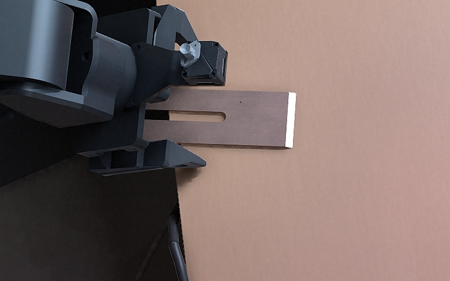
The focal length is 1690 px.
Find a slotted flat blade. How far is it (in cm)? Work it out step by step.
Pixel: (254, 115)
Edges: (218, 145), (220, 90)
Size in pixels = √((220 − 218)² + (145 − 90)²) = 55 px
Actual size ≈ 4.3 cm
Distance = focal length × actual size ÷ size in pixels = 1690 × 4.3 ÷ 55 = 132.1 cm
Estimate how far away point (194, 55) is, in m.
1.136
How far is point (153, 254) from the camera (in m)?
2.084
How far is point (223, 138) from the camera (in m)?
1.278
